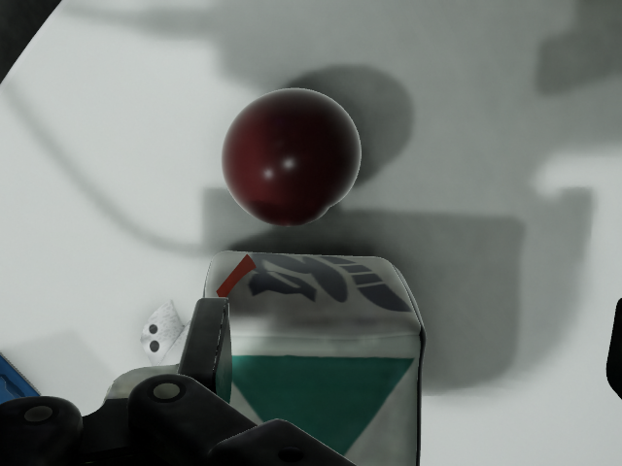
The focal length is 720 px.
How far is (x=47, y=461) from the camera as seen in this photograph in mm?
96

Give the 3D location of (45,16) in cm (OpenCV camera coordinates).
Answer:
(-36.7, -30.0, 98.2)

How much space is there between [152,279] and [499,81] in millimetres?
173

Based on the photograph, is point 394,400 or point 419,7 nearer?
point 394,400

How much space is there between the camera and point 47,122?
0.972ft

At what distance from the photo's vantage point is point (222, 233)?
0.316 metres

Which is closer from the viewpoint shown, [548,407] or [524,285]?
[524,285]

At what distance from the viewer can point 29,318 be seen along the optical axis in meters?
0.325

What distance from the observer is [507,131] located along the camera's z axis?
306 millimetres

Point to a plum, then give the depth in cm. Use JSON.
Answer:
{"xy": [314, 148], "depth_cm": 25.6}

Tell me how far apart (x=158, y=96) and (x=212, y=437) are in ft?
0.713

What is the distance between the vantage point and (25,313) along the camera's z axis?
12.76 inches

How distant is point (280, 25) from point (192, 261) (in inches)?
4.29

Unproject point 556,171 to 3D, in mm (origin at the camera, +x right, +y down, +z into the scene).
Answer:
(106, -27, 313)

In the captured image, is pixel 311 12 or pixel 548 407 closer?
pixel 311 12

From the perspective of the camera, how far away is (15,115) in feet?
0.966

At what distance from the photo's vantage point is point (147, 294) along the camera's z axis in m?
0.324

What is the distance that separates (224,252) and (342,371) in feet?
0.275
